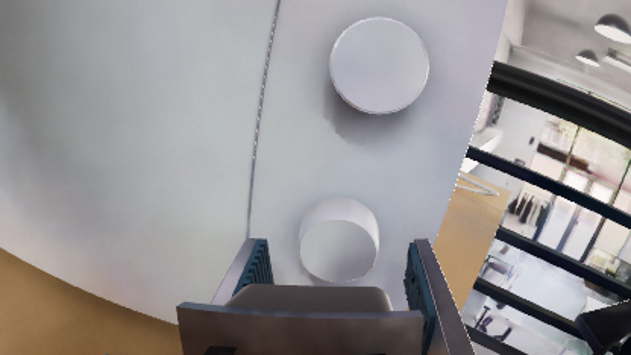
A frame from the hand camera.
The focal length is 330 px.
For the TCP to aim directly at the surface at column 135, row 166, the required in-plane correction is 4 in to the left and 1 in up.
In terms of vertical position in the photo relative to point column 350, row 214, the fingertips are further down.
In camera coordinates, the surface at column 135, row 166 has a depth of 6 in.
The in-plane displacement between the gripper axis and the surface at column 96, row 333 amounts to 7 in to the left and 3 in down.
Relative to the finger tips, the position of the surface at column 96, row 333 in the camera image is lower.
